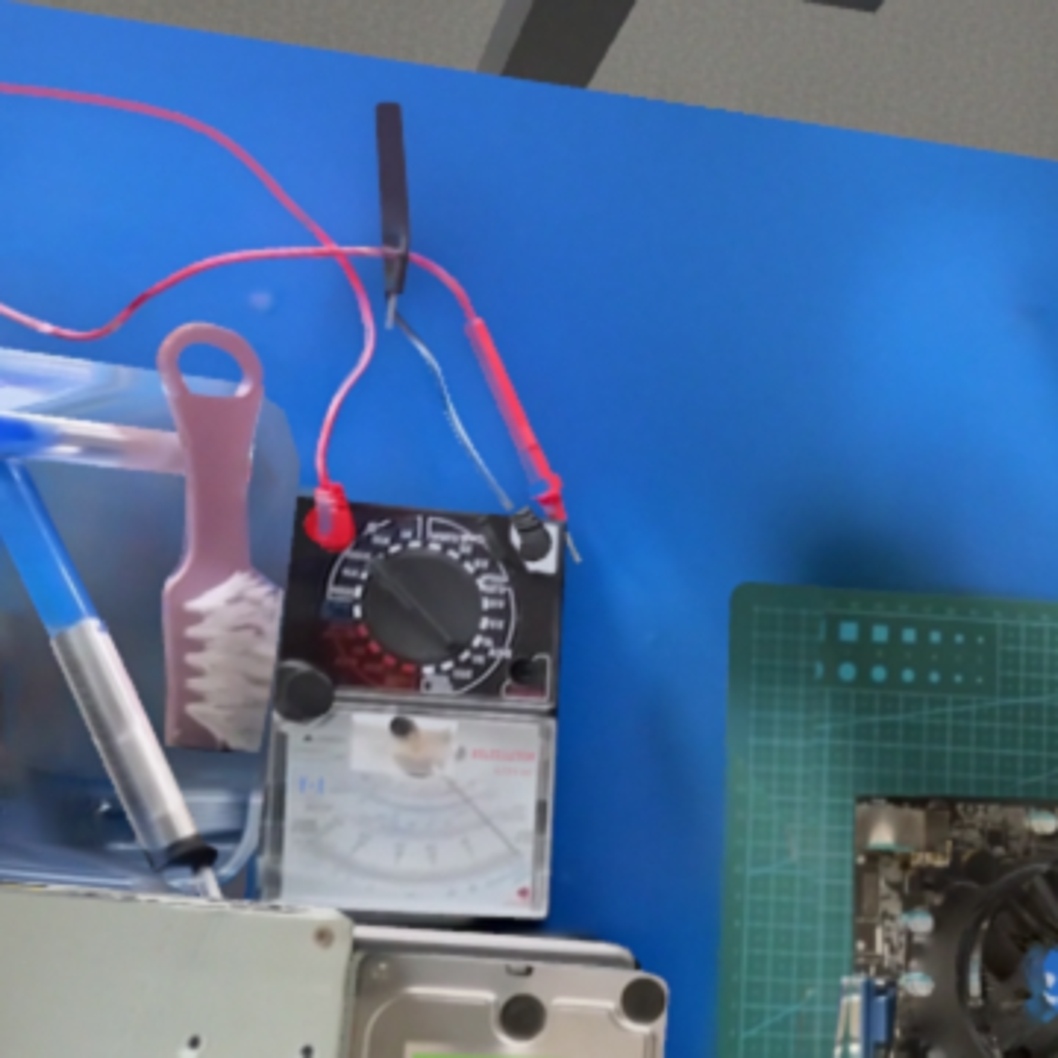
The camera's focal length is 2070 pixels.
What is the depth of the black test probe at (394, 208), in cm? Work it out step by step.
True size: about 7.3 cm
Edge pixels: (389, 102), (399, 293)
Apparent size = sqrt((399 - 389)^2 + (293 - 102)^2) = 191 px
Distance from the camera = focal length * true size / apparent size = 2070 * 7.3 / 191 = 79.1 cm
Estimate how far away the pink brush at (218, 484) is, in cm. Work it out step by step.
True size: about 14.8 cm
Edge pixels: (215, 326), (225, 752)
Apparent size = sqrt((225 - 215)^2 + (752 - 326)^2) = 426 px
Distance from the camera = focal length * true size / apparent size = 2070 * 14.8 / 426 = 71.9 cm
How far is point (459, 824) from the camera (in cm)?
73.0
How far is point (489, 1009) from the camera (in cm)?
67.2
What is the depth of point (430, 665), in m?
0.73
